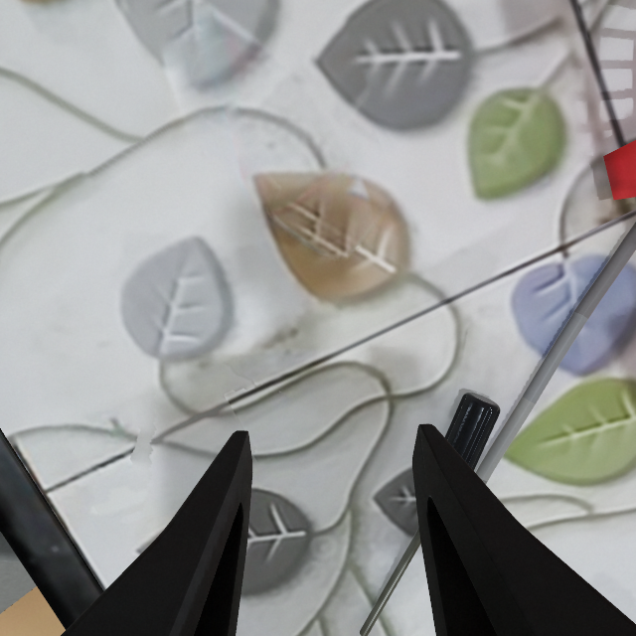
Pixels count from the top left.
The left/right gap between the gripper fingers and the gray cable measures 84 millimeters right.
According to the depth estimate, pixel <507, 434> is 170 millimeters from the camera.
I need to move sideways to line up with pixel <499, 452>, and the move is 65 millimeters right.
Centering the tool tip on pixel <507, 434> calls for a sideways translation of 68 millimeters right.
